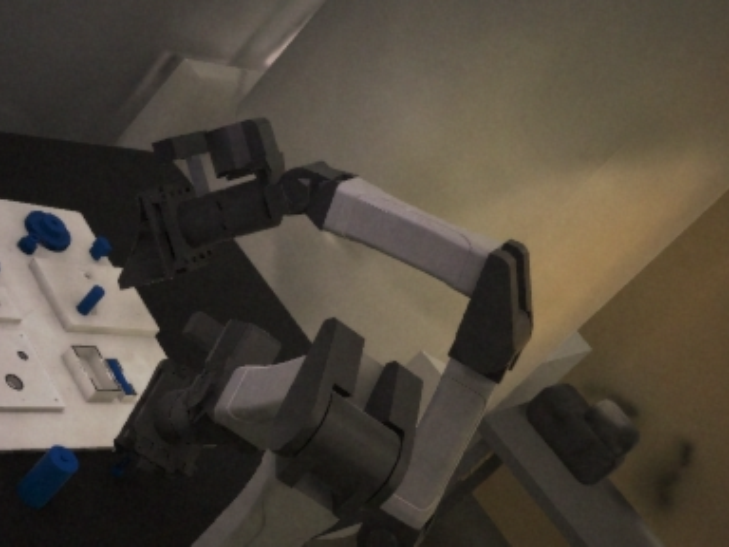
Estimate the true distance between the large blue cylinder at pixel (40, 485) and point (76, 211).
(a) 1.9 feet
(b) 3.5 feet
(a) 1.9 feet
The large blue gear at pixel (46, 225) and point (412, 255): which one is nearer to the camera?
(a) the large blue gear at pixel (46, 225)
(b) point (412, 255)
(b) point (412, 255)
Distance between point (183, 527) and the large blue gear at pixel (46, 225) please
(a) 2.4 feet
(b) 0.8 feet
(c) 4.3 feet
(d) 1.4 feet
(d) 1.4 feet
